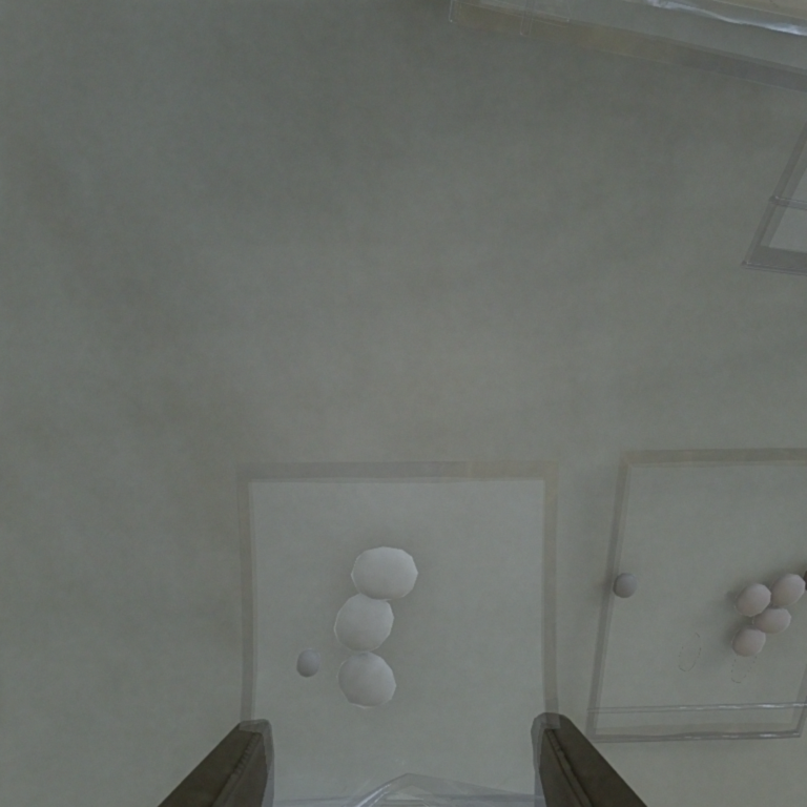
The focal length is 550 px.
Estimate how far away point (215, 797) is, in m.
0.067
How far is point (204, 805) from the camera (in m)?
0.065
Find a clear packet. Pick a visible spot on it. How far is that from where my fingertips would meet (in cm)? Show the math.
Where the fingertips would meet: pixel (402, 744), depth ~ 9.0 cm
Clear packet: pixel (350, 645), depth ~ 7.7 cm
Ahead = object depth - fingertip depth = 7.7 - 9.0 = -1.3 cm
Right of the fingertips ~ -0.7 cm
Down from the fingertips ~ -2.2 cm
Distance = sqrt(ahead**2 + right**2 + down**2) = sqrt((-1.3)**2 + (-0.7)**2 + (-2.2)**2) = 2.6 cm
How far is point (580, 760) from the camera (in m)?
0.074
